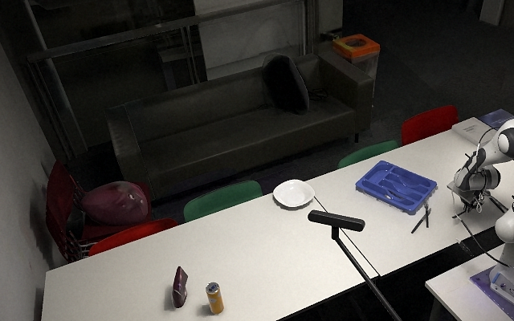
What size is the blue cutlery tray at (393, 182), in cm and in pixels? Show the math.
Physical span ≈ 34.3 cm
Edge pixels: (365, 174), (424, 198)
Span in pixels = √((424 - 365)² + (198 - 174)²) = 64 px
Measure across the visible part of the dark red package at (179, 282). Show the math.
Physical span ≈ 17.9 cm
Edge pixels: (178, 308), (180, 266)
Span in pixels = √((180 - 178)² + (308 - 266)²) = 42 px
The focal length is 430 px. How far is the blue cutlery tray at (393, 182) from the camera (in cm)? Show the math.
Depth = focal length · physical span / span in pixels = 430 · 34.3 / 64 = 230.5 cm
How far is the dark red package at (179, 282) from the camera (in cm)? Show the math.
Depth = focal length · physical span / span in pixels = 430 · 17.9 / 42 = 183.3 cm
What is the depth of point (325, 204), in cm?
231.3
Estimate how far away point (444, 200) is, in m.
2.25
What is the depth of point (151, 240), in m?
2.22
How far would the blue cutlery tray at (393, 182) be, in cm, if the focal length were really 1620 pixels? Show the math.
Depth = focal length · physical span / span in pixels = 1620 · 34.3 / 64 = 868.2 cm
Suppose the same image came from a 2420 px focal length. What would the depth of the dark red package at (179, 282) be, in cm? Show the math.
Depth = focal length · physical span / span in pixels = 2420 · 17.9 / 42 = 1031.4 cm
